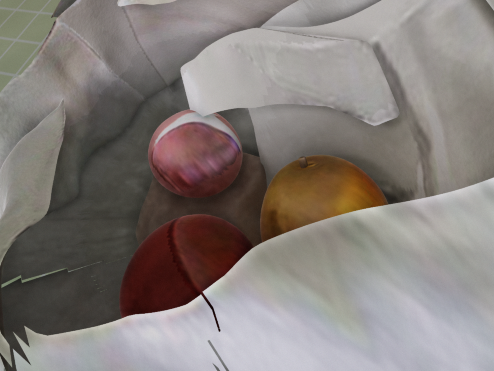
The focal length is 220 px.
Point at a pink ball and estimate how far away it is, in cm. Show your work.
Position in the image: (186, 169)
Opposite edges: (148, 148), (242, 159)
Apparent span = √((242 − 148)² + (159 − 148)²) = 95 px
Physical span ≈ 4.3 cm
Depth = focal length × physical span ÷ apparent span = 220 × 4.3 ÷ 95 = 10.0 cm
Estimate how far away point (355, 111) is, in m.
0.072
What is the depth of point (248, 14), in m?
0.110
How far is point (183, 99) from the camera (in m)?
0.171
